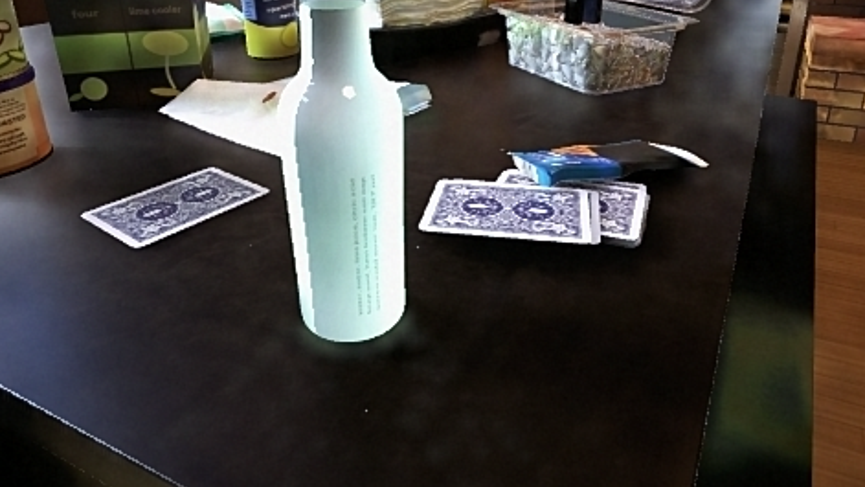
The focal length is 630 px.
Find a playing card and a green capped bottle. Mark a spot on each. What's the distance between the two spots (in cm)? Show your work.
Playing card: pixel (460, 203), depth ≈ 35.6 cm
Green capped bottle: pixel (353, 129), depth ≈ 22.8 cm
Gap in the image plane ≈ 5.4 cm
Depth gap = 35.6 - 22.8 = 12.8 cm
Distance = √(gap in the image plane² + depth gap²) = √(5.4² + 12.8²) = 13.9 cm
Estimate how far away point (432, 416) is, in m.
0.230
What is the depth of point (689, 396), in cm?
23.9
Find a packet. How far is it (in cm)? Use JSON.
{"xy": [588, 164], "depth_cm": 39.1}
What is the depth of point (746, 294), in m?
0.806
